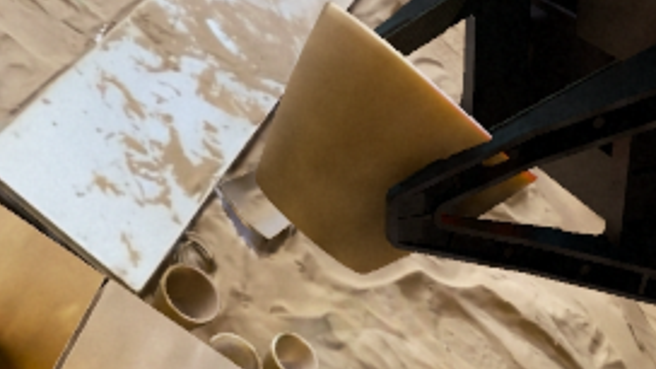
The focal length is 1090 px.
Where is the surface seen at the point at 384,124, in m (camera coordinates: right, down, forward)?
(0.013, -0.014, 0.255)

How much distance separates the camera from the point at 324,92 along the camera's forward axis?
0.865 ft

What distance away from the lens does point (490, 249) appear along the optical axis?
270mm

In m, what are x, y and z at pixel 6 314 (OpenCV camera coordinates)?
(-0.106, 0.043, 0.347)

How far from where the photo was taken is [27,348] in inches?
13.56

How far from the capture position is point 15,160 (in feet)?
3.35

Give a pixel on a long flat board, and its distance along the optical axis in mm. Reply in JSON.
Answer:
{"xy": [112, 170], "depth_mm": 1102}

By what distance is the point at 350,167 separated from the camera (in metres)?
0.26

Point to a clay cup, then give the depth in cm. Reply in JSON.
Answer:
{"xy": [358, 104], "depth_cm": 25.8}

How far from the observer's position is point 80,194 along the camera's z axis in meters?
1.05

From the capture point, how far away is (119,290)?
38.3 centimetres

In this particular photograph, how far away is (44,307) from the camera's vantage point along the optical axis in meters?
0.36
